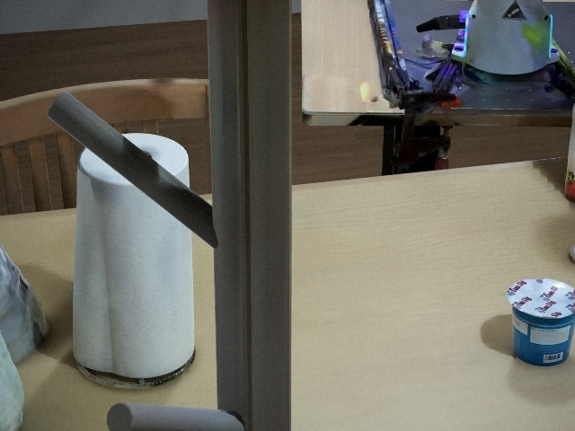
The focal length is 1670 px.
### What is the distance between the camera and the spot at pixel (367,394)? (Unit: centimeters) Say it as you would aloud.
Two hundred nine centimetres

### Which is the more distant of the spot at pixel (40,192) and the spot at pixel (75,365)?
The spot at pixel (40,192)

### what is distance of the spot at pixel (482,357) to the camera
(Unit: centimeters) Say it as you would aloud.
Two hundred sixteen centimetres

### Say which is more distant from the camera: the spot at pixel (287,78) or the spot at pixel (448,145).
The spot at pixel (448,145)

